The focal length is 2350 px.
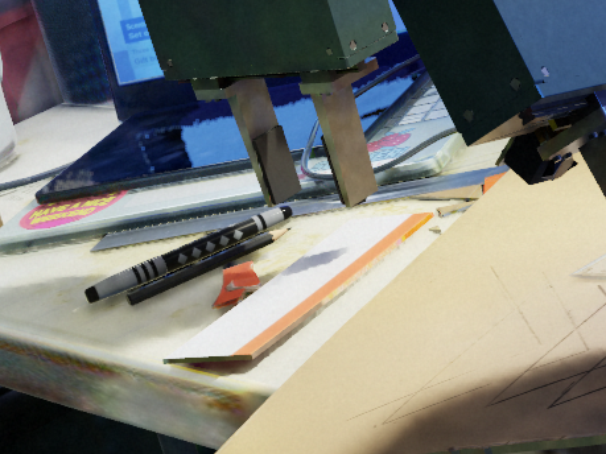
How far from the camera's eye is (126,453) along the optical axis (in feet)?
6.583

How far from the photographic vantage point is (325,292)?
126.7cm

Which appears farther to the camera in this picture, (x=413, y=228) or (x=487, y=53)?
(x=413, y=228)

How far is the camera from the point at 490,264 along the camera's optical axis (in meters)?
1.215

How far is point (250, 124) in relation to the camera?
1.337 m

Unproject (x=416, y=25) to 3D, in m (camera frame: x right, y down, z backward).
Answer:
(0.046, -0.081, -0.948)

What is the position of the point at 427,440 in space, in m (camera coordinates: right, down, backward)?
(0.054, 0.093, -1.021)

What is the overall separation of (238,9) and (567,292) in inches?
10.44

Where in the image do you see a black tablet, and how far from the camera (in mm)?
(156, 159), 1582 mm

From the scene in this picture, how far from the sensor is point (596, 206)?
1.248 meters

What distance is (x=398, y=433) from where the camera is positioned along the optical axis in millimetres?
1041

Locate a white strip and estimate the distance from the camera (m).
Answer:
(269,304), 1.275 m

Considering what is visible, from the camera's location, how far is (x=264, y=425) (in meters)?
1.116

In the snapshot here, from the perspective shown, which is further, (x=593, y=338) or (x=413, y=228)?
(x=413, y=228)

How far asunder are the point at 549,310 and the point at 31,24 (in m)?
0.899

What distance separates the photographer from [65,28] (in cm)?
187.1

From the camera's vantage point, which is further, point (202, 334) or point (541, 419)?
point (202, 334)

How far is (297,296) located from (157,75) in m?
0.485

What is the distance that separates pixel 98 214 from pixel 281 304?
28.9 cm
